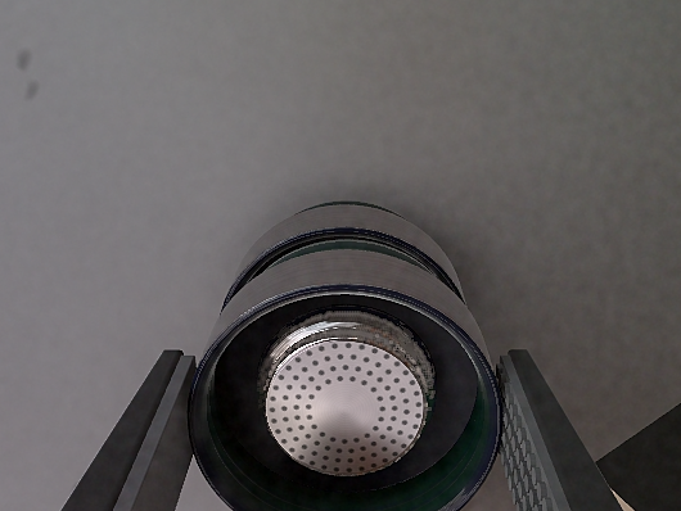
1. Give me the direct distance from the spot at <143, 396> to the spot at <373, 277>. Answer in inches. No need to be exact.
2 inches.
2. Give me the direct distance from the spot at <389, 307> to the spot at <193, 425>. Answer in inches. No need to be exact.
2 inches.
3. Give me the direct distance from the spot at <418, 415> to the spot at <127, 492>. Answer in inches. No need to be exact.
3 inches.
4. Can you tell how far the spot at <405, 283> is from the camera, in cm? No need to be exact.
15 centimetres.
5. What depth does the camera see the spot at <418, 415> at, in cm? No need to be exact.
17 centimetres.
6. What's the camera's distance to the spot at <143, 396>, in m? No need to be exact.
0.15 metres.
